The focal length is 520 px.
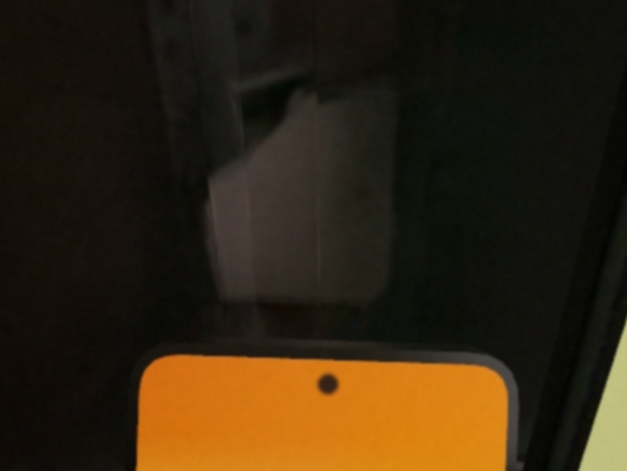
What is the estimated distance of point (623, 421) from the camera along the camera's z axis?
0.118 metres

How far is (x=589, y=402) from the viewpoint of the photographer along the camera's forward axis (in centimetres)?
11.9

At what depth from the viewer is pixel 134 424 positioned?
0.344ft

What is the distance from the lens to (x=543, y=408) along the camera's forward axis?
0.137 m

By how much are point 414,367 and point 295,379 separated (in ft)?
0.080

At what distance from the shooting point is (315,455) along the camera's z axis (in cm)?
10.4

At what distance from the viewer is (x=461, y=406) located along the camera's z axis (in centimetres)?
10.5

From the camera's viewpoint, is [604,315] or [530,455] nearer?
[604,315]

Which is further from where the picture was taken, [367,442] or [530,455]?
[530,455]

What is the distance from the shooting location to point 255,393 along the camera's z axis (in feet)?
0.344

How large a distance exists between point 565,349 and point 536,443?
34mm

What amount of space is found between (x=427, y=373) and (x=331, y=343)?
21 millimetres

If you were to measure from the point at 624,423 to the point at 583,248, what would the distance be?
0.042 metres

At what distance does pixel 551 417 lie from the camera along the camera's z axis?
0.420 ft

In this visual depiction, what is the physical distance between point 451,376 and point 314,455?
32 millimetres

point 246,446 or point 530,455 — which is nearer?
point 246,446

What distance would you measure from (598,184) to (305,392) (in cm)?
7.8

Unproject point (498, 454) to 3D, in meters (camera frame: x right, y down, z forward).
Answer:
(0.038, 0.045, 0.104)

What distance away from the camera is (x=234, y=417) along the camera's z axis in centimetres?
10.5

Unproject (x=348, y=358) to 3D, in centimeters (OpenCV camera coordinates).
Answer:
(0.7, 2.5, 10.5)

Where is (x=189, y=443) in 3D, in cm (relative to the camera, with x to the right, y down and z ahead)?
(-2.5, 4.2, 10.4)
